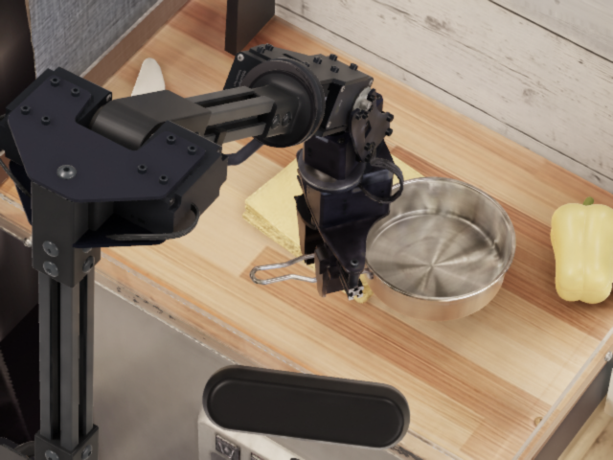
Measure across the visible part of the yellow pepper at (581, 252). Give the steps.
Physical size ≈ 6.2 cm
Edges: (581, 204), (581, 300)
Size in pixels = 300 − 204 = 96 px
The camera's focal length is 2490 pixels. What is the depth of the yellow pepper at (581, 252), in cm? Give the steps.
Depth = focal length × physical size / size in pixels = 2490 × 6.2 / 96 = 160.8 cm
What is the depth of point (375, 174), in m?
1.472
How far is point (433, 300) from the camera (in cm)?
153.3
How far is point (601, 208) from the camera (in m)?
1.604
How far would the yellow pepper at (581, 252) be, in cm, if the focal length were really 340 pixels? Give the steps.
Depth = focal length × physical size / size in pixels = 340 × 6.2 / 96 = 22.0 cm
